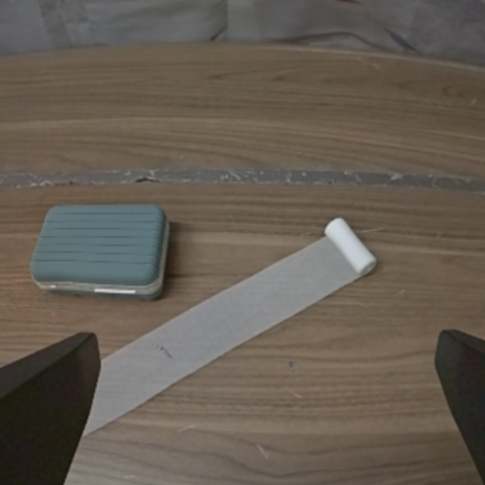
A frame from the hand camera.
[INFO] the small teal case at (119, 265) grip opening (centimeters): 8.2
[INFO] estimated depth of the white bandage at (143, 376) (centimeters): 37.4
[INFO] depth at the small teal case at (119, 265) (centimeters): 38.1
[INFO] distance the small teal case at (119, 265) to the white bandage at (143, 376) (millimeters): 93
